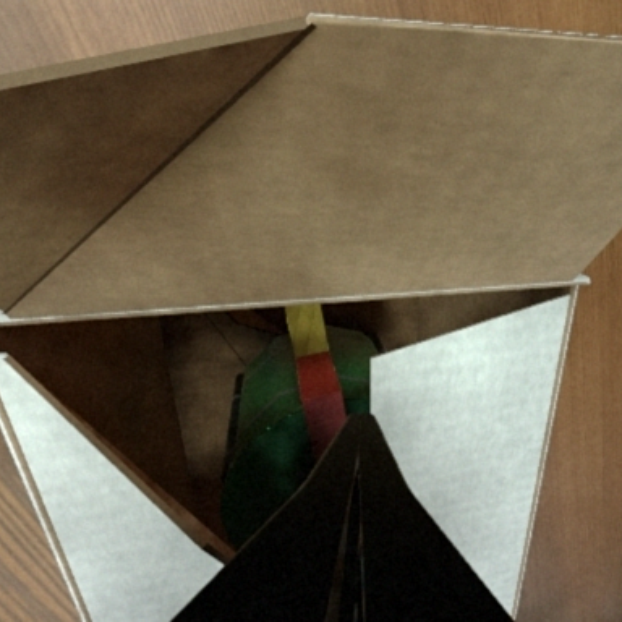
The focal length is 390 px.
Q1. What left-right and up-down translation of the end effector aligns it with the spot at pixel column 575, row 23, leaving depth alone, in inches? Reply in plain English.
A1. Approximately 4.1in to the right and 4.4in up.

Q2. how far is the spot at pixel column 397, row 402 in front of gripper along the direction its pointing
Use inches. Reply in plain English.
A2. I'd say 0.6in.

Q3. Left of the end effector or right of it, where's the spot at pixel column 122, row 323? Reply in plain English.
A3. It's left for the spot at pixel column 122, row 323.

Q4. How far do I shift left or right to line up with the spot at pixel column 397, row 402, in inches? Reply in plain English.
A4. I'd say 0.4in to the right.

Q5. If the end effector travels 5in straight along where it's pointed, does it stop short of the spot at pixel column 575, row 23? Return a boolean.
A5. True

